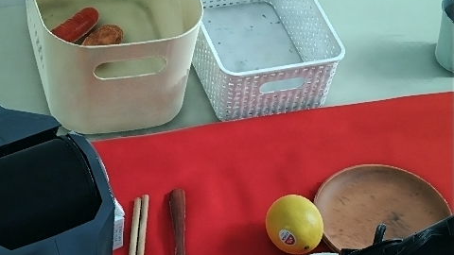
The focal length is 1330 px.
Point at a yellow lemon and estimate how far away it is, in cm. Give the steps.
Pixel: (297, 229)
Edges: (281, 198), (308, 252)
Apparent size = sqrt((308 - 281)**2 + (252 - 198)**2) = 60 px
Actual size ~ 6.2 cm
Distance from the camera = focal length * actual size / apparent size = 1330 * 6.2 / 60 = 137.4 cm
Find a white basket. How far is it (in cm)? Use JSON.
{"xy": [236, 37], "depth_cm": 162.0}
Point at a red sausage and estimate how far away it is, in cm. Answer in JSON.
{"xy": [90, 18], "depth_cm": 159.2}
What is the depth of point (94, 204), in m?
0.837
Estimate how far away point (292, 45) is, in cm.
161.6
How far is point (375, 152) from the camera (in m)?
1.500
